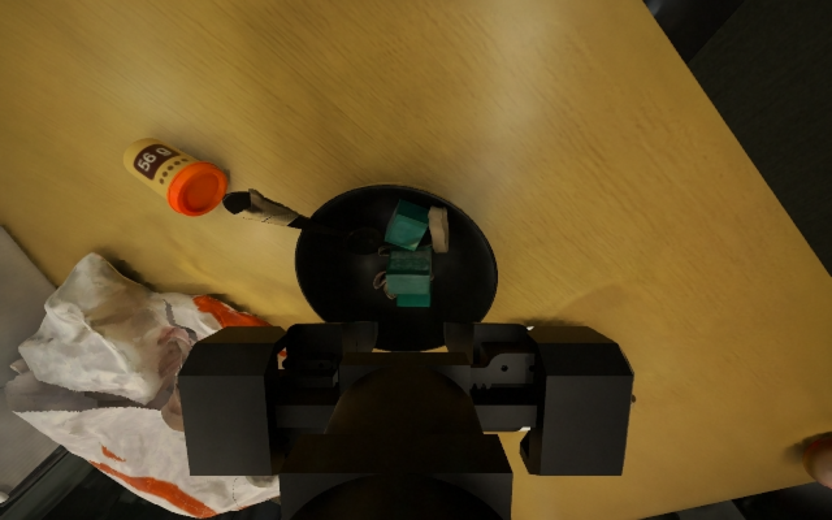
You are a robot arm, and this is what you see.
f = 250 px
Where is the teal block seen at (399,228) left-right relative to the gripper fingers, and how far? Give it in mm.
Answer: 10 mm to the left
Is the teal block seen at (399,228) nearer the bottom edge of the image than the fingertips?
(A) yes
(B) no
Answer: B
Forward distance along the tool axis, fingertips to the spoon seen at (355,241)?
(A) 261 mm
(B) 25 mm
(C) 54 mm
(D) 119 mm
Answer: C
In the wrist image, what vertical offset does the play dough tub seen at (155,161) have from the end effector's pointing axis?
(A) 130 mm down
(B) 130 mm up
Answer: B
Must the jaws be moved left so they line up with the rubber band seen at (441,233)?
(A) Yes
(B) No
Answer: B
